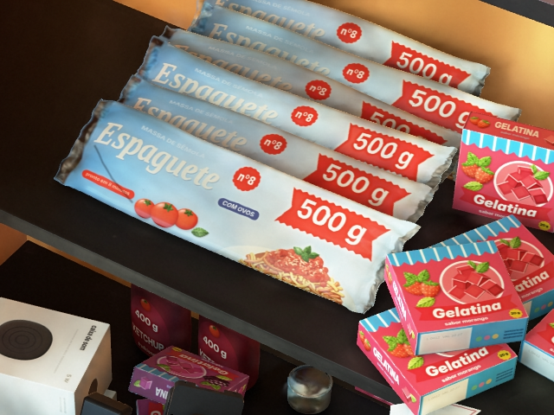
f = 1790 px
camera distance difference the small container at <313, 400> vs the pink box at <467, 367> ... 1.6 ft.
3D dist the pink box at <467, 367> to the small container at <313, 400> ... 1.7 ft.
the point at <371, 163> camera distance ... 4.9 ft.
